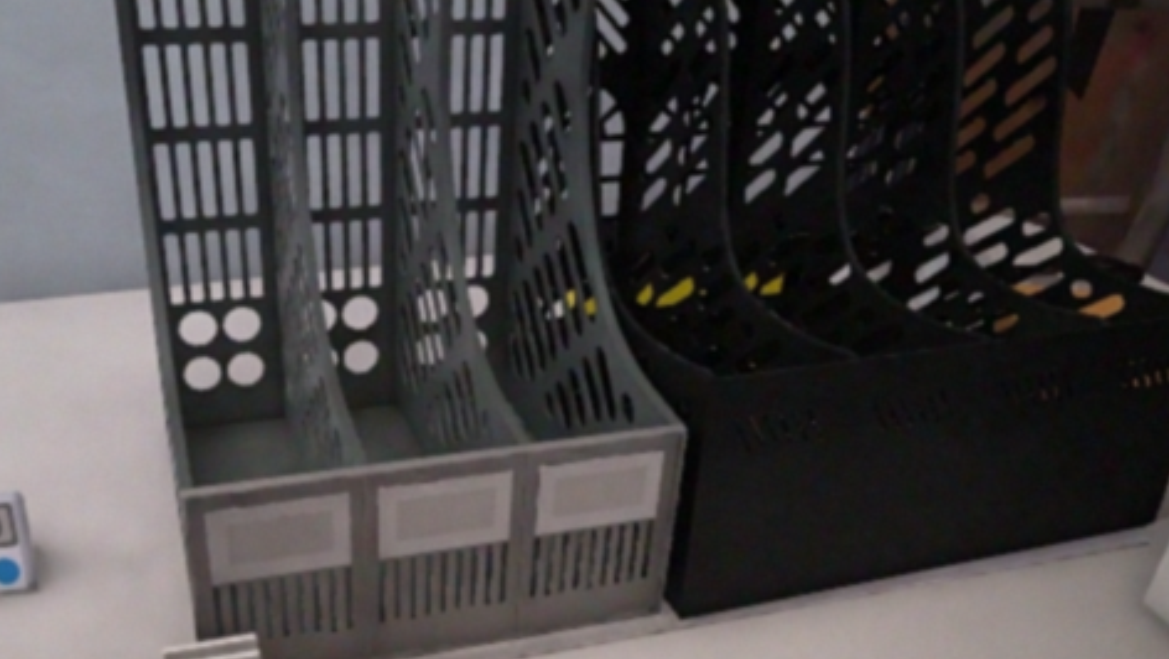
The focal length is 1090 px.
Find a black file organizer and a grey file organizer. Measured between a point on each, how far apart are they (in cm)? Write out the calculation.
Black file organizer: at (939, 447), depth: about 56.3 cm
Grey file organizer: at (484, 546), depth: about 51.5 cm
Gap across the image: about 24.2 cm
Depth gap = 56.3 - 51.5 = 4.8 cm
Total distance = sqrt(gap across the image^2 + depth gap^2) = sqrt(24.2^2 + 4.8^2) = 24.7 cm
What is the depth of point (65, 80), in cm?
82.5
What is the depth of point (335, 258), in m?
0.966
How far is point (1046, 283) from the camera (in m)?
0.980
